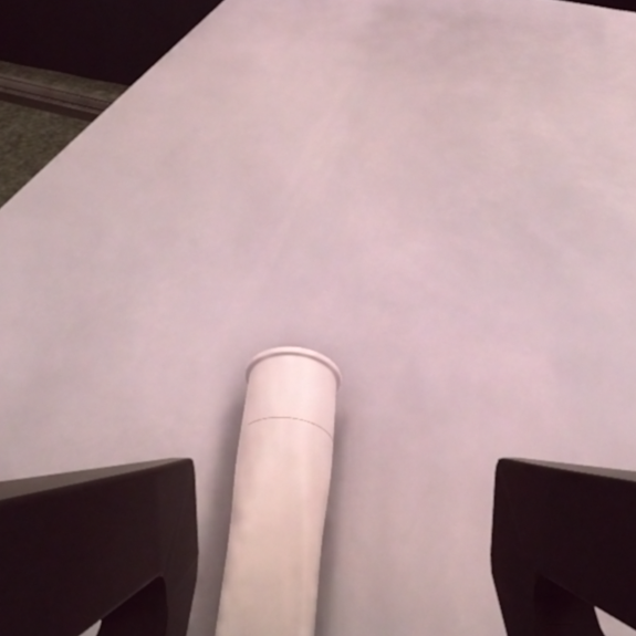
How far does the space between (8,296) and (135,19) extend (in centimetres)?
133.3

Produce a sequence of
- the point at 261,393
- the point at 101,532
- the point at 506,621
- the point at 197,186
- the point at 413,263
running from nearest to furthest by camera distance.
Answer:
1. the point at 101,532
2. the point at 506,621
3. the point at 261,393
4. the point at 413,263
5. the point at 197,186

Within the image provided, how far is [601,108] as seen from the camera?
30.8cm

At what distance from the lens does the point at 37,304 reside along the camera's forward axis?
199 mm

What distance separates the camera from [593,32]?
0.373m

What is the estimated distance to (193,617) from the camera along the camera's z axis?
13.9 cm

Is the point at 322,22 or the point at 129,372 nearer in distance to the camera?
the point at 129,372

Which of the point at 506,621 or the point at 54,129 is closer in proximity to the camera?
the point at 506,621

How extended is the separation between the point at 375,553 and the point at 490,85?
0.828 feet

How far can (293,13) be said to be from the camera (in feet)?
1.202

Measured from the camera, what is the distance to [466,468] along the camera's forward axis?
0.550ft

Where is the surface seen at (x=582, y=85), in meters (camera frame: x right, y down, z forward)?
(0.136, -0.120, 0.324)

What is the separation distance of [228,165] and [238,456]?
0.145 m

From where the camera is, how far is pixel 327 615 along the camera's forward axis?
0.141 m

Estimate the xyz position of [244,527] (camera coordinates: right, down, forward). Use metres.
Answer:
(-0.015, 0.044, 0.132)

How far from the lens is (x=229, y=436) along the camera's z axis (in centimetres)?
17.1

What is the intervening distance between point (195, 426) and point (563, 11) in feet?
1.194
